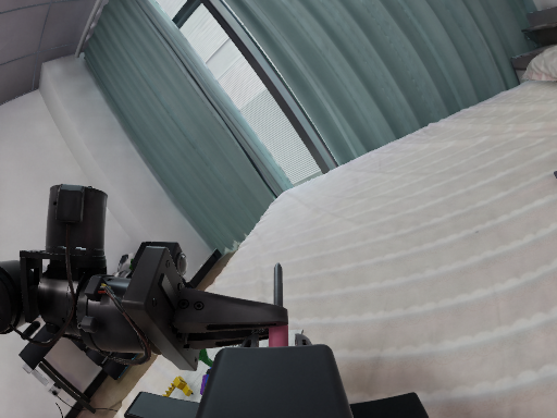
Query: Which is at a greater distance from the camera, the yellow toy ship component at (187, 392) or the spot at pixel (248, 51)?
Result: The spot at pixel (248, 51)
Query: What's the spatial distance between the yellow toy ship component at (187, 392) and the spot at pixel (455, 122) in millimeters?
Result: Approximately 1272 millimeters
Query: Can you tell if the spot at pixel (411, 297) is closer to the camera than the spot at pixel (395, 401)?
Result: No
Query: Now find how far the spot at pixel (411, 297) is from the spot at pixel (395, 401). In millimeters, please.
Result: Approximately 380 millimeters
